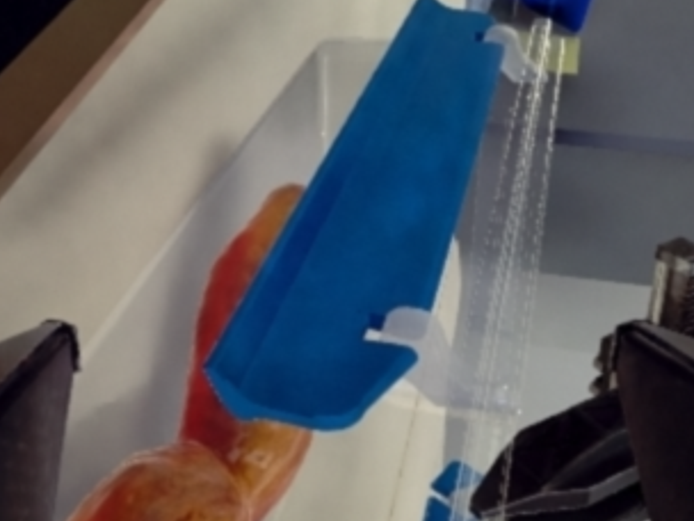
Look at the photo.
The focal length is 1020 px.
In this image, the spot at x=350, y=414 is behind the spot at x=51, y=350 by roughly 0.021 m.
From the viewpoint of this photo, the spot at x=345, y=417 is 0.112 m away.
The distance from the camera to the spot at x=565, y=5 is 1.752 m.
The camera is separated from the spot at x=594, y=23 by 1.858 m.
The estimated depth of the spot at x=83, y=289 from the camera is 0.147 m.
